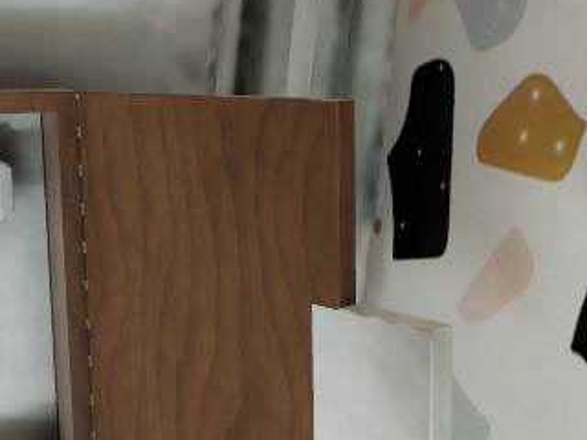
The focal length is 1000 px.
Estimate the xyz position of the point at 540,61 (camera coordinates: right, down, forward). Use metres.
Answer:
(0.060, -0.039, 0.242)

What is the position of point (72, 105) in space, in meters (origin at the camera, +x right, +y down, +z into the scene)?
(-0.043, -0.023, 0.197)

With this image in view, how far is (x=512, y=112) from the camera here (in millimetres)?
251

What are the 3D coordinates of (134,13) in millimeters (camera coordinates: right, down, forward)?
(-36, -47, 226)

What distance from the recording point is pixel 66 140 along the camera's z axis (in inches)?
7.77

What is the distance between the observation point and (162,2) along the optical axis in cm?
22.7

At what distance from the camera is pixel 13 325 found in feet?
0.728

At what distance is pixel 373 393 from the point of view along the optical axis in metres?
0.146

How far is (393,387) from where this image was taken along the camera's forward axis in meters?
0.143

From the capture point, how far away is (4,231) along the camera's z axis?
0.218 metres

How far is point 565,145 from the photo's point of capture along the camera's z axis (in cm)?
23.2

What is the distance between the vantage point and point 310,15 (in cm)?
27.9
